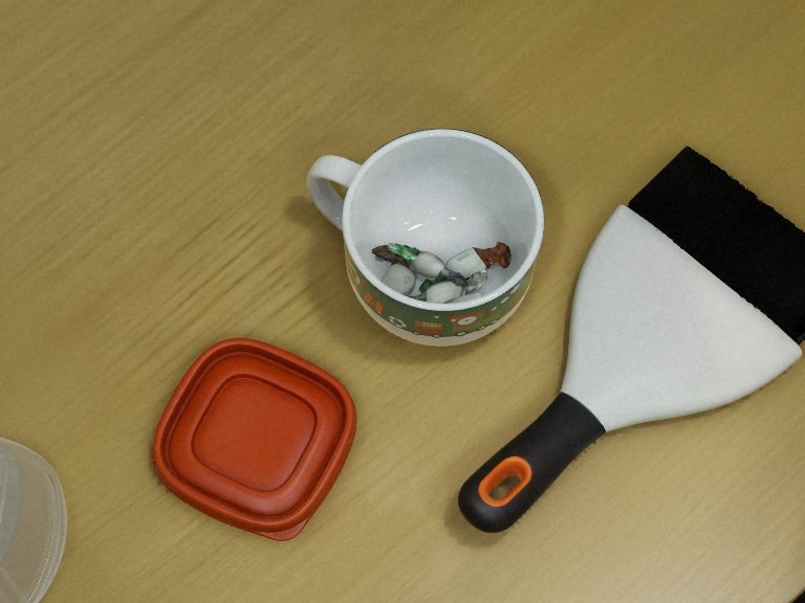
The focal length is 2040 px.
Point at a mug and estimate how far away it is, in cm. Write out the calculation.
Pixel: (437, 194)
Edges: (398, 137), (489, 332)
Size in the image = √((489 − 398)² + (332 − 137)²) = 215 px
Actual size ≈ 13.1 cm
Distance = focal length × actual size ÷ size in the image = 2040 × 13.1 ÷ 215 = 124.3 cm
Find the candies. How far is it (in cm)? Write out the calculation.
Pixel: (473, 261)
Edges: (448, 268), (510, 252)
Size in the image = √((510 − 448)² + (268 − 252)²) = 64 px
Actual size ≈ 4.0 cm
Distance = focal length × actual size ÷ size in the image = 2040 × 4.0 ÷ 64 = 127.5 cm
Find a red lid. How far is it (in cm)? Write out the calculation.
Pixel: (266, 449)
Edges: (171, 395), (337, 477)
Size in the image = √((337 − 171)² + (477 − 395)²) = 185 px
Actual size ≈ 11.4 cm
Distance = focal length × actual size ÷ size in the image = 2040 × 11.4 ÷ 185 = 125.7 cm
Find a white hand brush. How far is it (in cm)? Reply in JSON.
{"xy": [658, 349], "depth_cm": 124.9}
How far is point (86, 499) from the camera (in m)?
1.237
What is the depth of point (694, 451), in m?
1.255
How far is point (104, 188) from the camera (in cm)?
132.0
